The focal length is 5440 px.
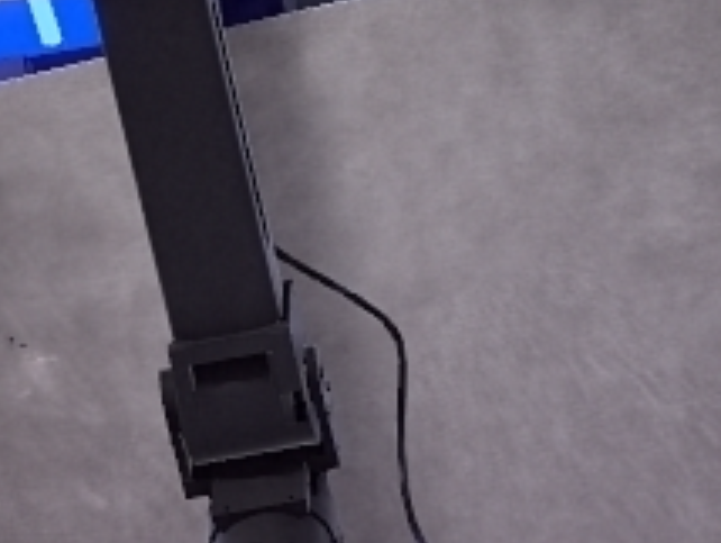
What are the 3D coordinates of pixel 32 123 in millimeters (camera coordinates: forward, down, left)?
(2857, -78, 172)

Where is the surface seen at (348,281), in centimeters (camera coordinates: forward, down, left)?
(280.8, 0.5, 0.6)

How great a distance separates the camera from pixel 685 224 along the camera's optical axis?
279.1 cm

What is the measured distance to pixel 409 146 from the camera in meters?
2.823

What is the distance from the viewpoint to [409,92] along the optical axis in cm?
283.1

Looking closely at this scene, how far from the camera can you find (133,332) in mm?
2818

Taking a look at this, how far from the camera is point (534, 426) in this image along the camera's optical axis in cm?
277.3

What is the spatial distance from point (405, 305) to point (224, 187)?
319 millimetres

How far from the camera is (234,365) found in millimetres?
2538

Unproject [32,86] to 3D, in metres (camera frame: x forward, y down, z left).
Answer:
(2.862, -0.097, 0.173)

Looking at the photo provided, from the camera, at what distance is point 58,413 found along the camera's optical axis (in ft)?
9.225

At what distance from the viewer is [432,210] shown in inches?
110.71

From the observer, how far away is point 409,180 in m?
2.818
